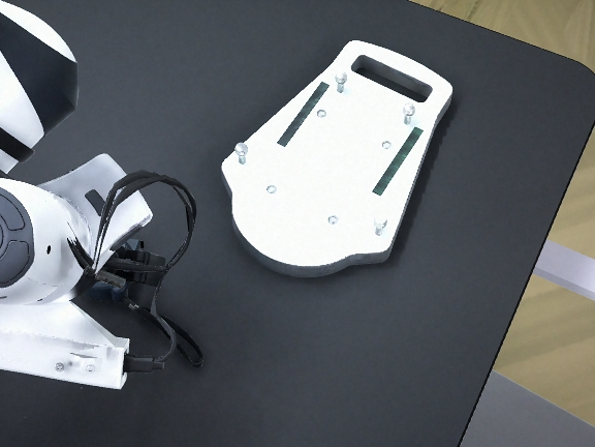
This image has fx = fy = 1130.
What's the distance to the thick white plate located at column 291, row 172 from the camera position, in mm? 1132 mm
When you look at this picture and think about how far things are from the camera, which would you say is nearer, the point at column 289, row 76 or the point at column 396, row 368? the point at column 396, row 368
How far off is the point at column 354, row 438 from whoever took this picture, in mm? 1017 mm
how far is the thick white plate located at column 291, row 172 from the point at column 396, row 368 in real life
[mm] 224 mm
